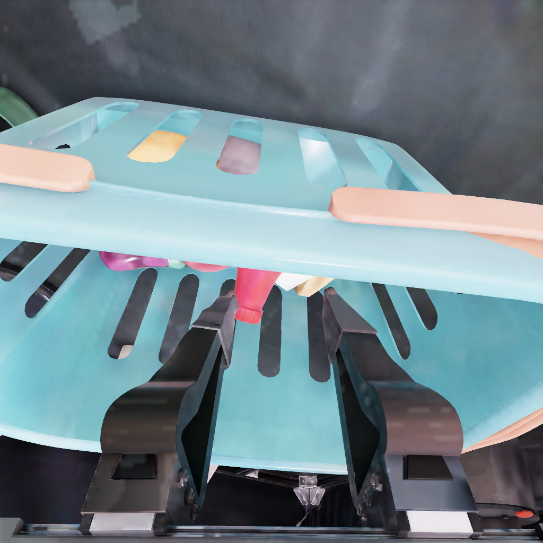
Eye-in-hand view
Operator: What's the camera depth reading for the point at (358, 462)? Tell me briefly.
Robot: The depth is 124 mm.
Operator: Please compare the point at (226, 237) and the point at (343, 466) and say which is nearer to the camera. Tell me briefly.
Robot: That would be the point at (226, 237).
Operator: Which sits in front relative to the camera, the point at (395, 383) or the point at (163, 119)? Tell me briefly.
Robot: The point at (395, 383) is nearer.
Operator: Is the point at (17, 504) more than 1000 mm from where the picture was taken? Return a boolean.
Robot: False
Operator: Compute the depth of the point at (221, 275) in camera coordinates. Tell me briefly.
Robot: That's 268 mm.
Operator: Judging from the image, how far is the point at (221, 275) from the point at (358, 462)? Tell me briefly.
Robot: Approximately 170 mm.
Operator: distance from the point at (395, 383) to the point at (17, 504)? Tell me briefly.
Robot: 648 mm or so.
